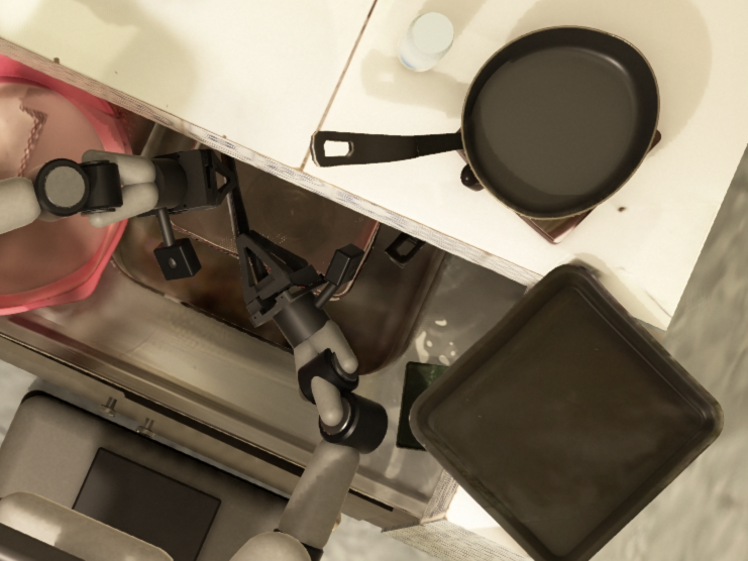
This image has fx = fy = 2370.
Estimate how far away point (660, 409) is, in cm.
249.9
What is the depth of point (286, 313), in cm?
278.0
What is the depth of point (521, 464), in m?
2.49
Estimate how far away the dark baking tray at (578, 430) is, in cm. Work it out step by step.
Physical span ~ 25.6 cm
Edge pixels: (477, 504), (652, 336)
Apparent span = sqrt((652 - 477)**2 + (504 - 336)**2) = 243 px
Depth = focal length * physical span / apparent span = 2370 * 25.6 / 243 = 249.7 cm
